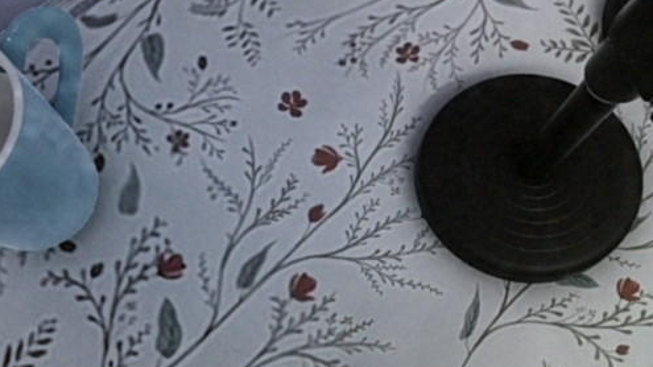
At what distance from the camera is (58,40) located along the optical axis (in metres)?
0.291

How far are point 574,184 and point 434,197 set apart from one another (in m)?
0.069

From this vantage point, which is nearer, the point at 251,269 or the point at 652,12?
the point at 652,12

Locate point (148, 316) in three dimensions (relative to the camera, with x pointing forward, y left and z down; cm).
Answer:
(32.6, 9.7, 7.2)

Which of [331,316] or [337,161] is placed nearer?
[331,316]

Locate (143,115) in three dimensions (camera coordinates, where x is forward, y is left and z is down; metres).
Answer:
(0.362, 0.111, -0.041)

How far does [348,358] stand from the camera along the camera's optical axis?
1.040 ft

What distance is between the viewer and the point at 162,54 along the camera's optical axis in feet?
1.230

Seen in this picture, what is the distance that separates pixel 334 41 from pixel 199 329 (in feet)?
0.611

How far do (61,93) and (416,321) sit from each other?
8.70 inches

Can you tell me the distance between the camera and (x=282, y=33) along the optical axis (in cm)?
37.7

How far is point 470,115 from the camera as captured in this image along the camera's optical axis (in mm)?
336

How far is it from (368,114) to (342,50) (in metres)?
0.044

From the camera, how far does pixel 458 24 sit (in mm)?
375

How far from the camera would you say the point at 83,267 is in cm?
33.5

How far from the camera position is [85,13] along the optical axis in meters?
0.386
